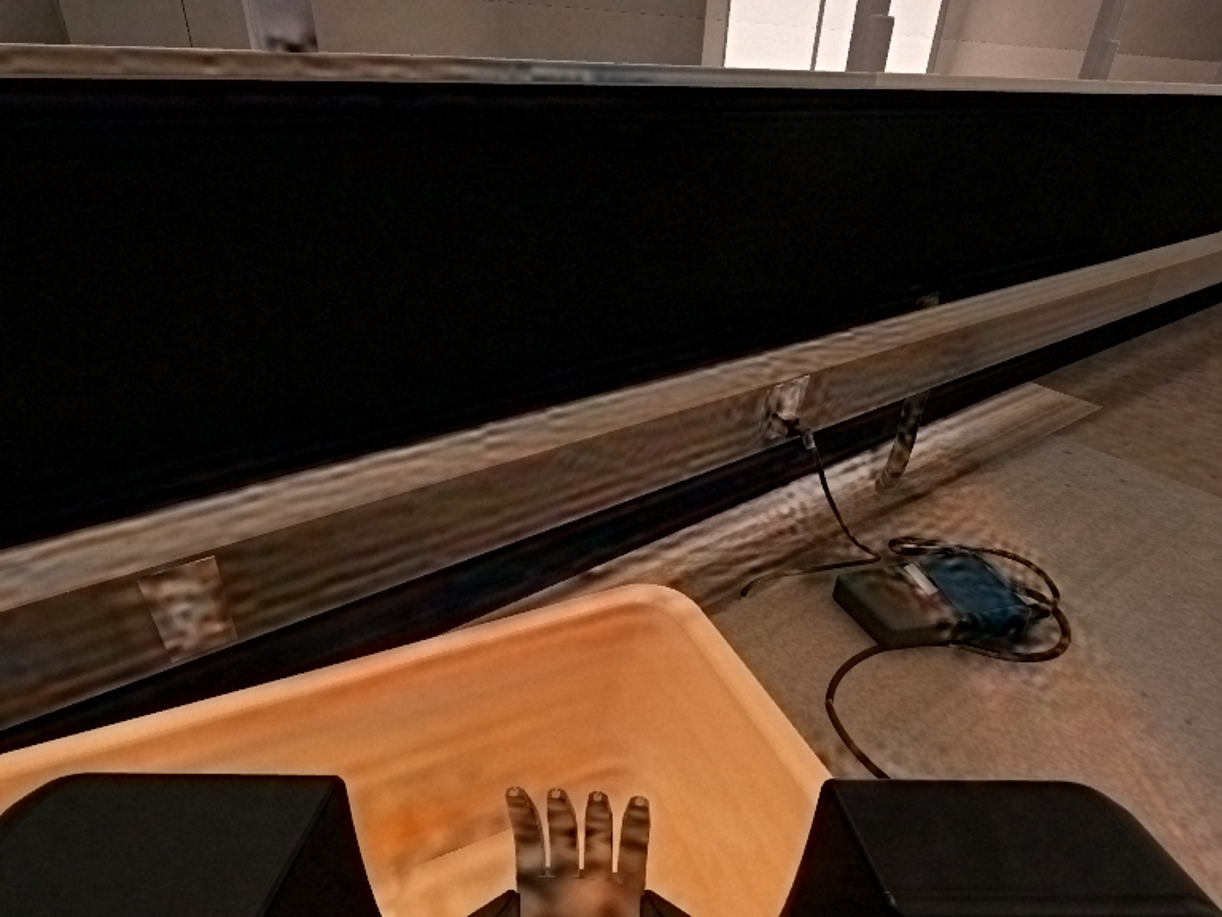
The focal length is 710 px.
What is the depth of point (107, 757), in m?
0.27
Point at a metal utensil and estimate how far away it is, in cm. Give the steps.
Position in the image: (614, 892)
Edges: (515, 851), (647, 851)
Apparent span = 647 − 515 = 132 px
Physical span ≈ 2.4 cm
Distance from the camera = focal length × physical span ÷ apparent span = 710 × 2.4 ÷ 132 = 12.9 cm
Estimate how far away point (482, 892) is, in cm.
34.7
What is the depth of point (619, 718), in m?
0.38
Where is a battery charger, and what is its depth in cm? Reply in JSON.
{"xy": [945, 612], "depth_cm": 113.7}
